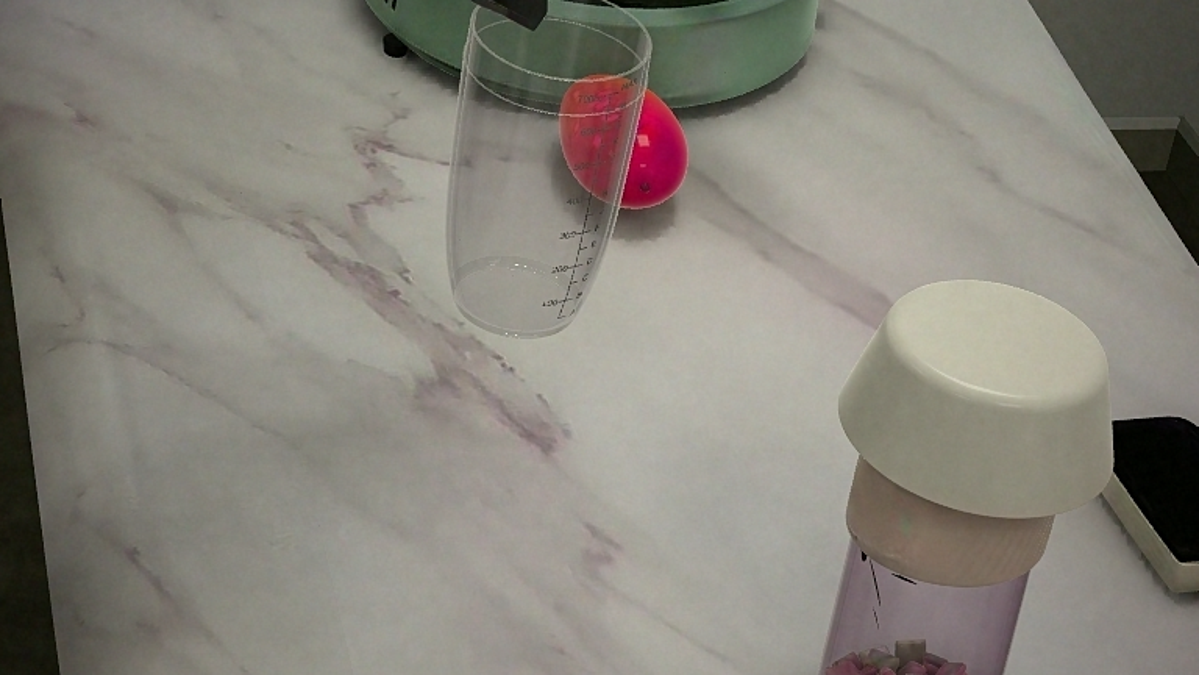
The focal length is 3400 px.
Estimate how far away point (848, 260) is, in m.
1.845
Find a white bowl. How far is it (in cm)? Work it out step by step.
Location: (954, 391)
Edge pixels: (838, 399), (1110, 399)
Size in the image = 1110 - 838 = 272 px
Actual size: about 11.3 cm
Depth = focal length * actual size / size in the image = 3400 * 11.3 / 272 = 141.2 cm
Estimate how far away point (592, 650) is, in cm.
153.3
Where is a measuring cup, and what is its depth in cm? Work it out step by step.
Location: (501, 257)
Edge pixels: (451, 156), (625, 177)
Size in the image = sqrt((625 - 451)^2 + (177 - 156)^2) = 175 px
Actual size: about 8.3 cm
Depth = focal length * actual size / size in the image = 3400 * 8.3 / 175 = 161.3 cm
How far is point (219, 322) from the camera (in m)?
1.709
